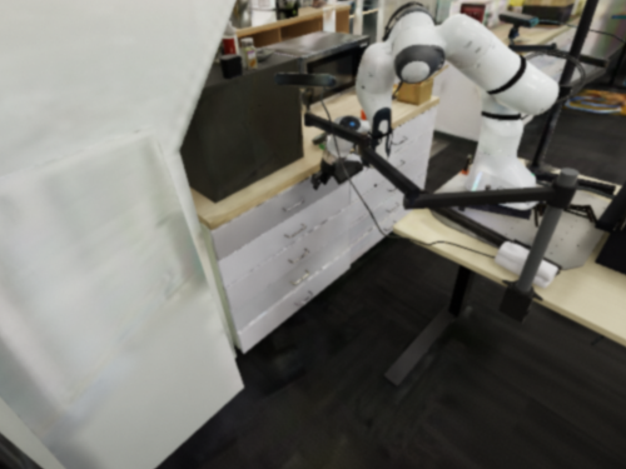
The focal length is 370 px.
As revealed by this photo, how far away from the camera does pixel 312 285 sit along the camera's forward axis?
1905 mm

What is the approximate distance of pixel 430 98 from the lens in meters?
2.031

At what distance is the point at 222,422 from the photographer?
160.8 cm

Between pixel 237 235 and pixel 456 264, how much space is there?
1476mm

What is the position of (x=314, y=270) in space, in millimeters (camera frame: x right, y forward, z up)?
(5, 1884, -180)

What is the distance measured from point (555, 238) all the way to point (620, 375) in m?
1.088

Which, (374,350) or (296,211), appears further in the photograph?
(374,350)

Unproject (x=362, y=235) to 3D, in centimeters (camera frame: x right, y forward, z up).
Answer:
(27.5, 210.4, -0.2)

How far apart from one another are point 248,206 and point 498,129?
84.9cm

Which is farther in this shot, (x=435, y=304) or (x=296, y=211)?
(x=435, y=304)

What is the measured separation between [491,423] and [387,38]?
152.8 centimetres

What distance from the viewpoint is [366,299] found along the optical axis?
209.9 centimetres

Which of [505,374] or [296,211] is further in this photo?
[505,374]

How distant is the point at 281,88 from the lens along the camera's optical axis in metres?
1.314

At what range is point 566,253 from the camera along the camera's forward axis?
3.468ft

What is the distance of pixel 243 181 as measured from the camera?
1.381 metres

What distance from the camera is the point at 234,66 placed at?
114.0 cm
